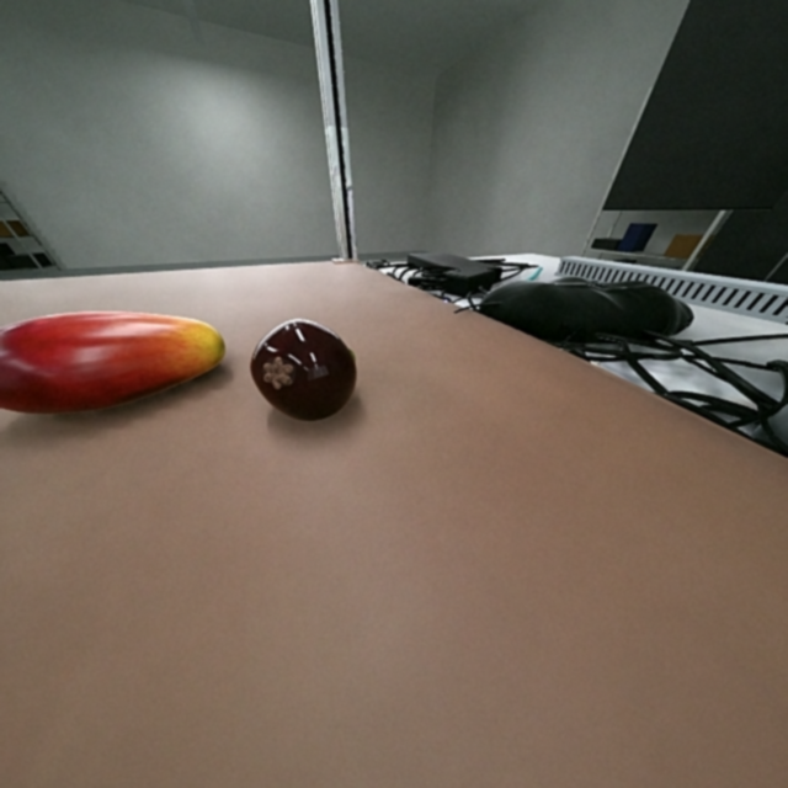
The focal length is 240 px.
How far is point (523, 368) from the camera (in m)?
0.205
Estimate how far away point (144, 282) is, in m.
0.452
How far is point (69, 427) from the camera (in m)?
0.149
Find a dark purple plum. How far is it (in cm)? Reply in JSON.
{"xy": [324, 374], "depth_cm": 13.1}
